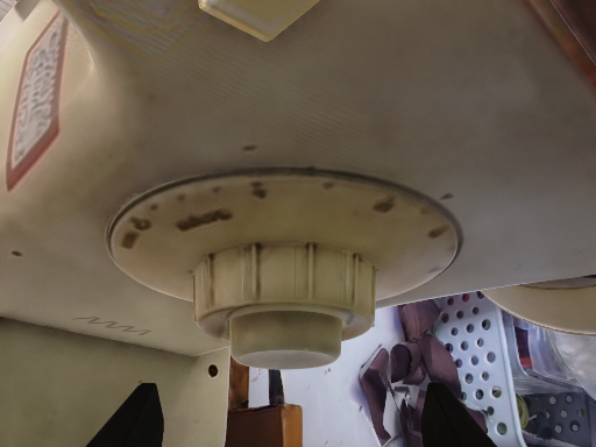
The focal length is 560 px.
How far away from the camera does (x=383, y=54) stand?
0.070 meters

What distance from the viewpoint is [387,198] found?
0.100 metres

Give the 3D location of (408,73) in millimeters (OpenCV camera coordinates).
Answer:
(14, -19, 73)

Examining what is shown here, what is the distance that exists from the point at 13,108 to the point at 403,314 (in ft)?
1.206

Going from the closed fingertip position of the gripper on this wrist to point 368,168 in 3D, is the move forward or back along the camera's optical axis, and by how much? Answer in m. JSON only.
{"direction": "back", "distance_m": 0.025}

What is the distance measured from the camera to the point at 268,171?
9.5 cm

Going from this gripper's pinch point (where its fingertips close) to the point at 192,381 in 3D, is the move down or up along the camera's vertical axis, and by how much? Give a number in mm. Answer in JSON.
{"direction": "down", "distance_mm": 23}

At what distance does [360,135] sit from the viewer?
0.281 feet

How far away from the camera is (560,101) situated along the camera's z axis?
7.7 centimetres

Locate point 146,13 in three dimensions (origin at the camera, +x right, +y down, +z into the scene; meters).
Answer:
(-0.018, -0.024, 0.065)

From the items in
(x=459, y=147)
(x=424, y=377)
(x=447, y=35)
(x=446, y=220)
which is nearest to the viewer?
(x=447, y=35)

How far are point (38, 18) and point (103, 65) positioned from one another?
8.3 centimetres

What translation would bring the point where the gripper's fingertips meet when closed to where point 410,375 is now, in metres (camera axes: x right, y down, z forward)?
(0.087, 0.079, 0.313)

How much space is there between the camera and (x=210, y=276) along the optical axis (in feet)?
0.375

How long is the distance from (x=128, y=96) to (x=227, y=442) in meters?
0.222

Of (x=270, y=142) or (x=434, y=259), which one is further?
(x=434, y=259)

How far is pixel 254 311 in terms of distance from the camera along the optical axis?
11.1 centimetres

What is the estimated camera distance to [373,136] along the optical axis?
86mm

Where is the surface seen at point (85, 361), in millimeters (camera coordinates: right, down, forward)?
(-71, 46, 188)

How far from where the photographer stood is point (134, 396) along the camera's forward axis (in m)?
0.108

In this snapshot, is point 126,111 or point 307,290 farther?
point 307,290

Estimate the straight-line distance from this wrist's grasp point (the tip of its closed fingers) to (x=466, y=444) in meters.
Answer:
0.038

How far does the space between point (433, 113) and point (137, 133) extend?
45mm

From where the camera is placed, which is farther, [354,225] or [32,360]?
[32,360]

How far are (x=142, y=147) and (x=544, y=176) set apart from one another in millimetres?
67

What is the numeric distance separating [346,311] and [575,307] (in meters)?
0.081

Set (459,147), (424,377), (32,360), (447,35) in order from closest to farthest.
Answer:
(447,35) → (459,147) → (32,360) → (424,377)
